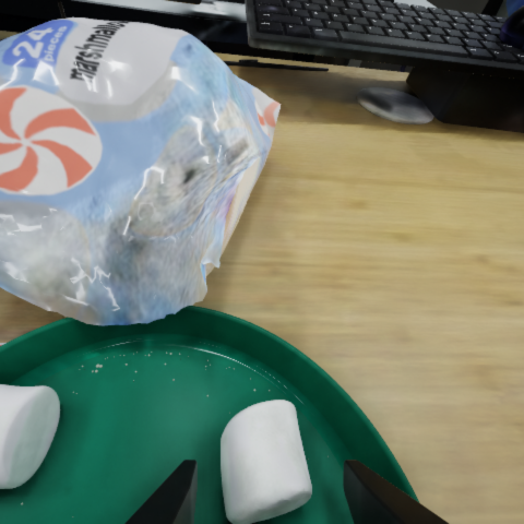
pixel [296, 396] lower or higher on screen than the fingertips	higher
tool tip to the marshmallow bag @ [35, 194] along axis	1.1 inches
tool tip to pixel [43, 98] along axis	1.2 inches
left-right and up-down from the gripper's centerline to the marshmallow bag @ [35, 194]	3.6 inches left and 3.7 inches up
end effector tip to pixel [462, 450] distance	3.7 inches
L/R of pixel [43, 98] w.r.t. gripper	left
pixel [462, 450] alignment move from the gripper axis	3.4 inches right and 0.5 inches down
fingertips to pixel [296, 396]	0.6 inches right, 0.4 inches up and 1.4 inches forward
